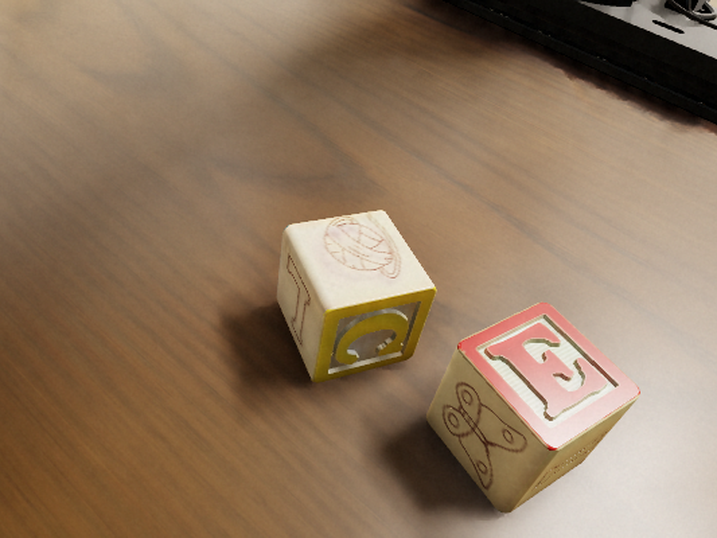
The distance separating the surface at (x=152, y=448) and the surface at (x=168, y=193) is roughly 9.3 centimetres.
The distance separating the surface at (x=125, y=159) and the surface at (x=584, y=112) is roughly 20.3 centimetres.
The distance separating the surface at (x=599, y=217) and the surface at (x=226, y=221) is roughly 13.5 centimetres.
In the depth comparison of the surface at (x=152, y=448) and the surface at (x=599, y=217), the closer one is the surface at (x=152, y=448).
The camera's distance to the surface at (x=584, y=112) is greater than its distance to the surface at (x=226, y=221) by 9.1 centimetres.
